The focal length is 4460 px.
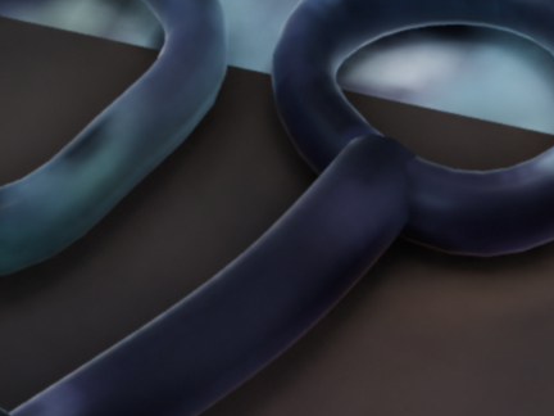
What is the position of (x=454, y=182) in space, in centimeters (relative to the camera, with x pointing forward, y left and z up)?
(60.0, -2.4, 0.3)

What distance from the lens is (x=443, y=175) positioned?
23.66 inches

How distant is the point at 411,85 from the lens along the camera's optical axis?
0.639m

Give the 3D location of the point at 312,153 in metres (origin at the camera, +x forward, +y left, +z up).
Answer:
(0.615, -0.005, 0.008)

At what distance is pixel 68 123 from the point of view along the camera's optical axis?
25.03 inches

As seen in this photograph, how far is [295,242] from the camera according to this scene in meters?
0.586

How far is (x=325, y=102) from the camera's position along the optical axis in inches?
24.18

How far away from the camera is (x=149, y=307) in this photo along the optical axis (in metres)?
0.607

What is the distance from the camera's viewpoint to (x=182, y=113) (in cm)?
61.9

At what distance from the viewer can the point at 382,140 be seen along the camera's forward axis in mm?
605

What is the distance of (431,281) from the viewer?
0.608m
